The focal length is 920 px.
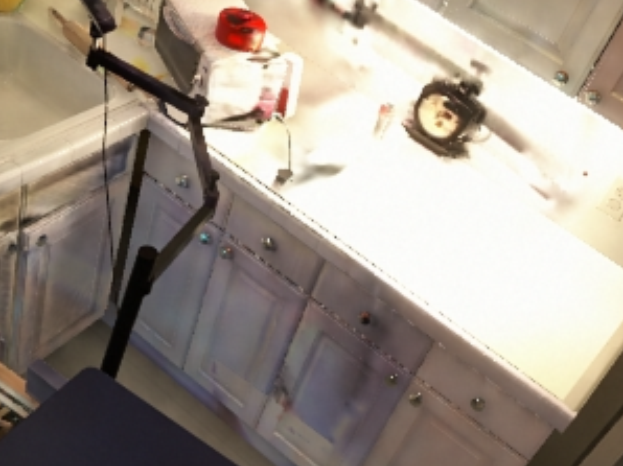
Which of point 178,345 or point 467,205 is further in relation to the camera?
point 178,345

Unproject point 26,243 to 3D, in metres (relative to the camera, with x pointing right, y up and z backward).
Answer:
(-0.714, -0.026, -2.302)

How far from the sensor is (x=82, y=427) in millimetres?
1493

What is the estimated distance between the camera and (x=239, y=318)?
102.16 inches

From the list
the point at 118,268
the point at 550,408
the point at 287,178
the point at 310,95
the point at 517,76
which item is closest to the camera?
the point at 550,408

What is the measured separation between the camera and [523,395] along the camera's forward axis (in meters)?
2.086

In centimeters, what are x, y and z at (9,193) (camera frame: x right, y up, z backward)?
(-70.8, 9.3, -216.1)

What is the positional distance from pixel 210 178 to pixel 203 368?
3.936ft

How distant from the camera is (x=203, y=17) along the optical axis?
2.485 m

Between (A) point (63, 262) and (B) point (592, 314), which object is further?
(A) point (63, 262)

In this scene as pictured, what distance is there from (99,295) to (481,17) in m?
1.411

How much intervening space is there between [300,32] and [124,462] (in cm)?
171.2

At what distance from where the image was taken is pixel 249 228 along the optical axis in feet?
7.935

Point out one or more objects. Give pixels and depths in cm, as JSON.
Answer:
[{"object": "red lid", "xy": [235, 32], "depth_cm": 236.4}]

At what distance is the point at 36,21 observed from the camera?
2.598m

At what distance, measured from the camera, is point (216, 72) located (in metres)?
2.334

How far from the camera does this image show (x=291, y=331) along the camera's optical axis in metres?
2.492

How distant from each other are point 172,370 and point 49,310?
1.692 feet
